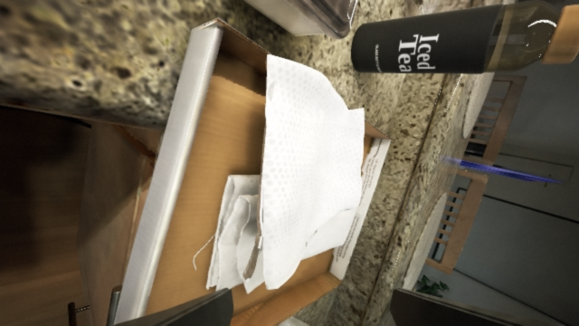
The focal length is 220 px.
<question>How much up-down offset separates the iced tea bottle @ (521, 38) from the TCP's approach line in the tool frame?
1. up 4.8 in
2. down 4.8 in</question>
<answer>1</answer>
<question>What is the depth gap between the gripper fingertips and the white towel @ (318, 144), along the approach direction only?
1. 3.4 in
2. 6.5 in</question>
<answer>2</answer>
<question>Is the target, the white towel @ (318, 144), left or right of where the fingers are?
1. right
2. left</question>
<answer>1</answer>
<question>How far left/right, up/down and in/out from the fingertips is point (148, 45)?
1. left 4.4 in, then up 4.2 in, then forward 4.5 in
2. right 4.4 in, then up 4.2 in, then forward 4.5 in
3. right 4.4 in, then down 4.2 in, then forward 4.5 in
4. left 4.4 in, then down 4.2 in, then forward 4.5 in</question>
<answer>1</answer>
